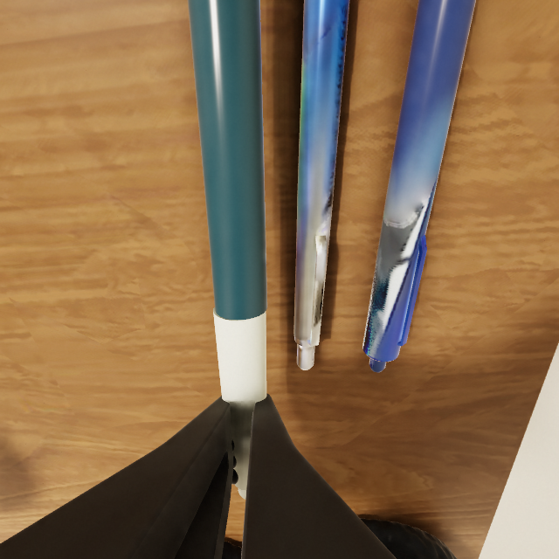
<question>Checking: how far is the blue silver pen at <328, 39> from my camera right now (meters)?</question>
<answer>Around 0.069 meters</answer>
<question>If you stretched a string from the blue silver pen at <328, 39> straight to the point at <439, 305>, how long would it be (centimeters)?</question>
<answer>Around 8.4 centimeters</answer>
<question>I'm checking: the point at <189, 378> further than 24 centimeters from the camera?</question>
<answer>No</answer>
